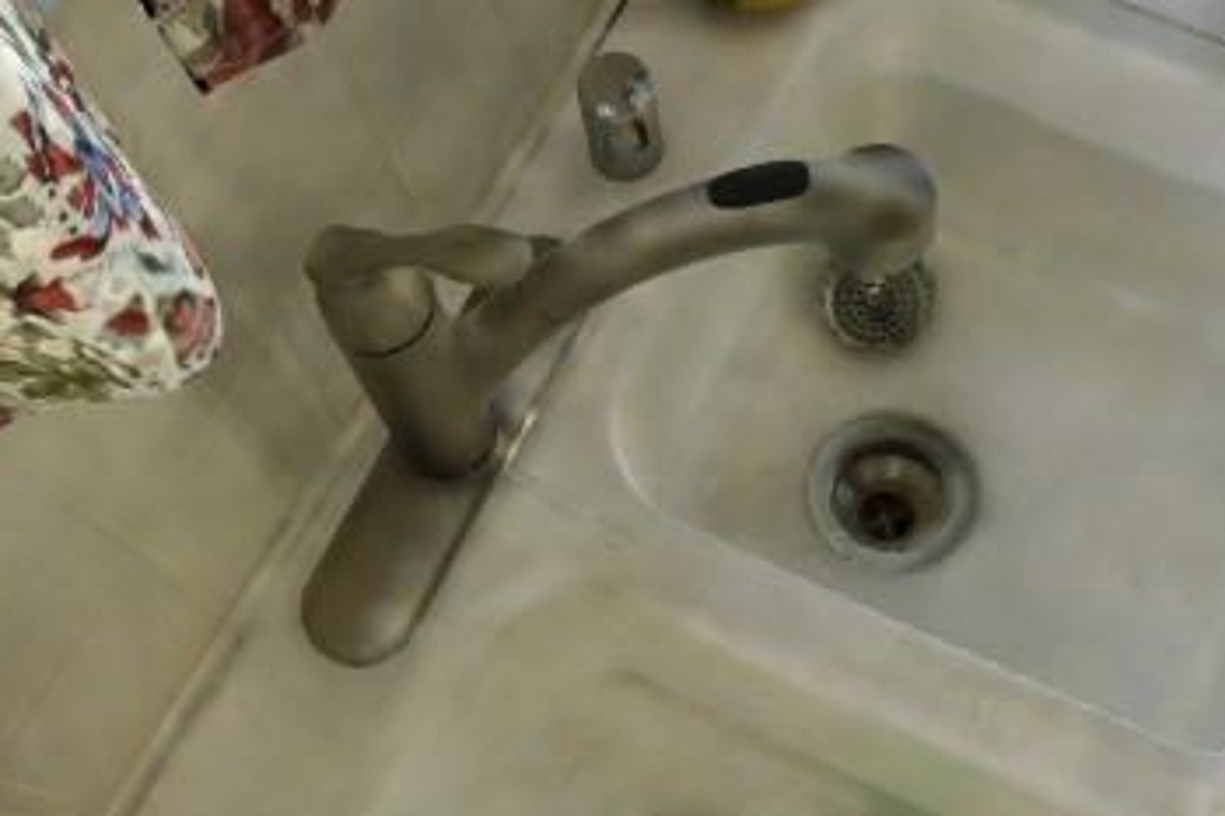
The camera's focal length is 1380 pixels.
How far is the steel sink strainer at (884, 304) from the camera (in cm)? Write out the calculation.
Physical size: about 8.5 cm
Endpoints: (815, 307), (937, 303)
Size in the image = sqrt((937 - 815)^2 + (307 - 303)^2) = 122 px
Depth = focal length * physical size / size in the image = 1380 * 8.5 / 122 = 96.1 cm
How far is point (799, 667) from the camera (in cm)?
74.4
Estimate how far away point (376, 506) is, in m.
0.725
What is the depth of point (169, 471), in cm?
60.6
